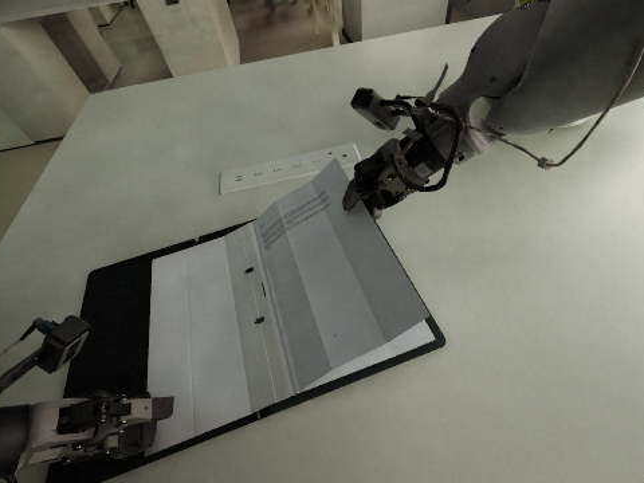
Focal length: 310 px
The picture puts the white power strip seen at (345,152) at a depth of 658 millimeters.
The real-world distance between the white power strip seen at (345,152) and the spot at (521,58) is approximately 426 millimeters.
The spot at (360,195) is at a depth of 410 millimeters.
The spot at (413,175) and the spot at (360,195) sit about 74 millimeters from each other.
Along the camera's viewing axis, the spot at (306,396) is 374 millimeters out.
